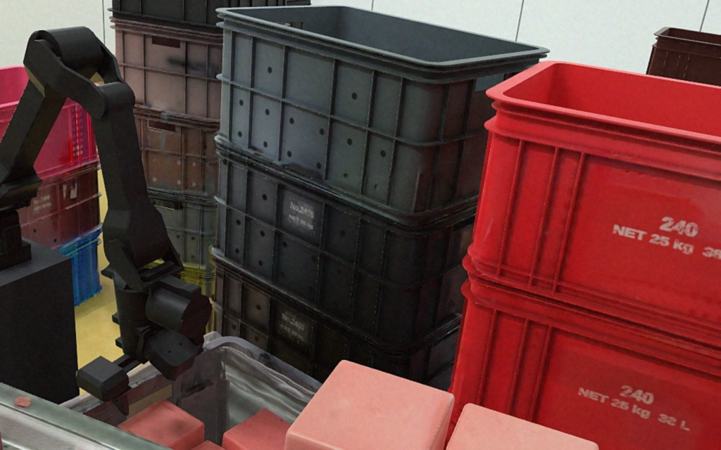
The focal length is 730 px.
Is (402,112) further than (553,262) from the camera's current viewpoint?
Yes

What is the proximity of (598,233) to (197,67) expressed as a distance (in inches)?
53.92

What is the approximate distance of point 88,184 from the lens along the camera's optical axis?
2.341 meters

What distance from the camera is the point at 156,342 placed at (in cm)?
96.9

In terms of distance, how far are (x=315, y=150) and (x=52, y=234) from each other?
53.33 inches

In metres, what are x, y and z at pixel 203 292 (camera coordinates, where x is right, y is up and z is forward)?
(-0.477, -0.207, 2.238)

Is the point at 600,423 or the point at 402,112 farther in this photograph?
the point at 402,112

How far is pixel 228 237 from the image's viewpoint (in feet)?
4.785

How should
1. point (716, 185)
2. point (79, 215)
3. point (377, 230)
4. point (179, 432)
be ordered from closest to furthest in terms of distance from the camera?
point (716, 185) < point (179, 432) < point (377, 230) < point (79, 215)

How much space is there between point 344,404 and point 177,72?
1679 millimetres

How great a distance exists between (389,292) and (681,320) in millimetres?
472

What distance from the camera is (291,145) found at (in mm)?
1264

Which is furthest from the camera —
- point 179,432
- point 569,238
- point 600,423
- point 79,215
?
point 79,215

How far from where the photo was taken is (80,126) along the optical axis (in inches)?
88.32

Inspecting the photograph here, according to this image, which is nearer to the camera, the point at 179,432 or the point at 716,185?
the point at 716,185

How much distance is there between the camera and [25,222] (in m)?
2.149

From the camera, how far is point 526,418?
3.376ft

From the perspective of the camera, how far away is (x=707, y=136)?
2.641ft

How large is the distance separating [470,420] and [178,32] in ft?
5.579

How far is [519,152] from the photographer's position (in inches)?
35.53

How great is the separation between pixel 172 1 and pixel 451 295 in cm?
114.1

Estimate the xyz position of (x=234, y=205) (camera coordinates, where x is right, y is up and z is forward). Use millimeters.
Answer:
(-245, 38, 1424)

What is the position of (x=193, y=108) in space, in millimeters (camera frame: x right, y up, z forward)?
(-458, 321, 2022)
